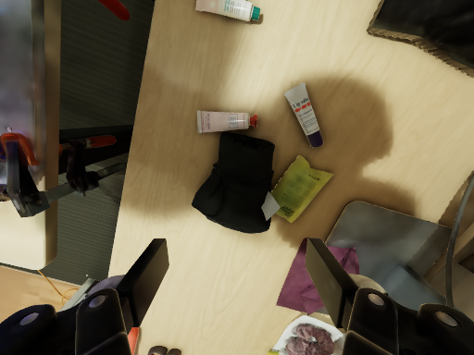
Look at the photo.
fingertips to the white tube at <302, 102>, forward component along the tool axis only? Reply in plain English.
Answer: The white tube at <302, 102> is 131 mm ahead.
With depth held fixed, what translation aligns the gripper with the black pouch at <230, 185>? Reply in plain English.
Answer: 10 mm to the left and 4 mm up, roughly.
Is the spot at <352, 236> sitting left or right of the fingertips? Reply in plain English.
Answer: Confirmed: right.
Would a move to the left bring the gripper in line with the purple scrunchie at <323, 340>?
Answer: no
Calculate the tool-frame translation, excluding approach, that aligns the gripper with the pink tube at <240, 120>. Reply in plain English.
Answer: To center the pink tube at <240, 120> on the tool axis, the gripper moves 4 mm to the right and 88 mm up.
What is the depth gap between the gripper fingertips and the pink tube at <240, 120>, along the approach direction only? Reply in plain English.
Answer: Approximately 127 mm.
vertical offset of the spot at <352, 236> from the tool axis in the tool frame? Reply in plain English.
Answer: In the gripper frame, the vertical correction needed to align with the spot at <352, 236> is 94 mm down.
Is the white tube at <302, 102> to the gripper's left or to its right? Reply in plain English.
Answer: The answer is right.
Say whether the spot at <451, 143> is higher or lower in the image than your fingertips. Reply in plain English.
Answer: In the image, the spot at <451, 143> appears higher than the fingertips.
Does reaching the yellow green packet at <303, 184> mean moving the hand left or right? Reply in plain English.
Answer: For the yellow green packet at <303, 184>, it's right.
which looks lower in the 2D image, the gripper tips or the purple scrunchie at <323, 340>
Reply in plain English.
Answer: The purple scrunchie at <323, 340> is lower in the 2D image.
